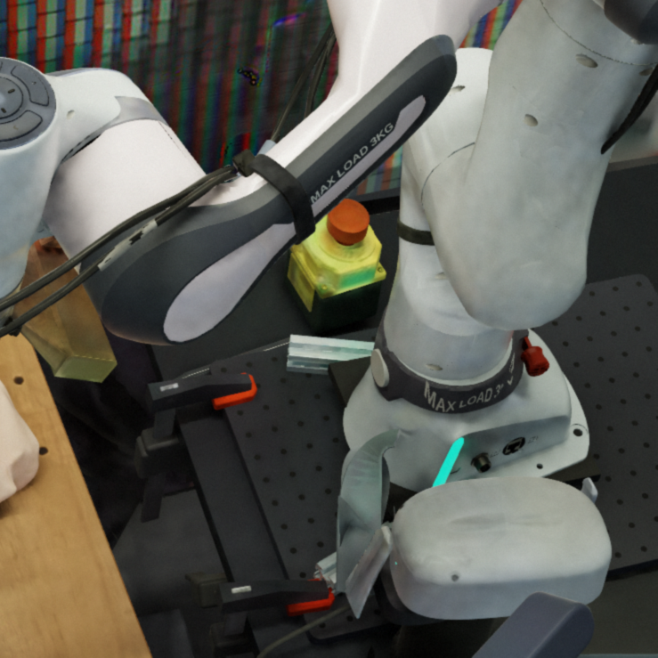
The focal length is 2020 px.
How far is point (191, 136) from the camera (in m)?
2.880
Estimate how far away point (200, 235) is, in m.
1.134
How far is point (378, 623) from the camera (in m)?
1.748
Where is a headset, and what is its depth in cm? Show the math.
Position in the image: (452, 559)
Endpoints: (336, 526), (607, 530)
Apparent size = √((607 - 336)² + (530 - 526)²) = 271 px
Physical size ≈ 22.8 cm
Distance = focal length × physical size / apparent size = 2020 × 22.8 / 271 = 169.9 cm
